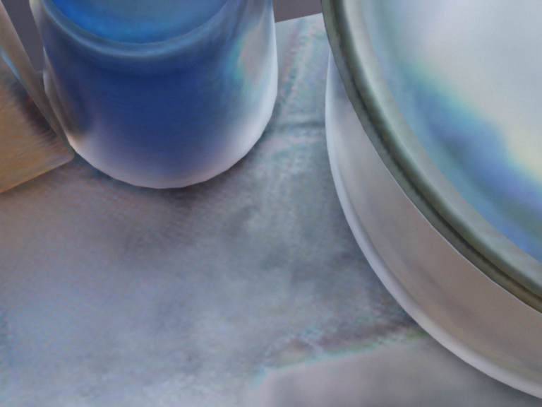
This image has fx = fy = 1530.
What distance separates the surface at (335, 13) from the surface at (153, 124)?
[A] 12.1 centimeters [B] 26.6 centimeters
A
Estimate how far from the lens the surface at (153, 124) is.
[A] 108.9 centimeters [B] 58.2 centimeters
B
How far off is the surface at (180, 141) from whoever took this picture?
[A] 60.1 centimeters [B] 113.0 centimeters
A
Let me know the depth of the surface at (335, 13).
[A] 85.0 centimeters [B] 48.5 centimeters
B
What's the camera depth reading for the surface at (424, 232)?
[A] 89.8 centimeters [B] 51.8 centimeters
B
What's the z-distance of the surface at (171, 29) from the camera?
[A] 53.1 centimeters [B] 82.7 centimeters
A
